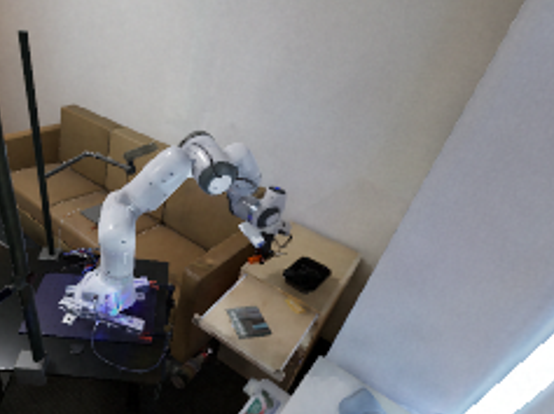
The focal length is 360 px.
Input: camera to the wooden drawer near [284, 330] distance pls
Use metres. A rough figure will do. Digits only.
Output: 1.5
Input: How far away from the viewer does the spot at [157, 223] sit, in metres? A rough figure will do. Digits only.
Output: 2.3
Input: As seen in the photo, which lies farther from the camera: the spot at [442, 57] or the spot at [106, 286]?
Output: spot at [442, 57]
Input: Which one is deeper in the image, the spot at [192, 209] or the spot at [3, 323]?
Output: spot at [192, 209]
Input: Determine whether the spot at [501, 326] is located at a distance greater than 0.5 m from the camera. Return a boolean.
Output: True
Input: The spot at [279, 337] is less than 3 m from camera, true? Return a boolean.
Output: True
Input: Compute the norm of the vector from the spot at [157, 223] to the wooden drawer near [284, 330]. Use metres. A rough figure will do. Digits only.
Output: 1.3
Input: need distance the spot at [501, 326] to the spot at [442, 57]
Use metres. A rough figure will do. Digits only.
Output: 1.0
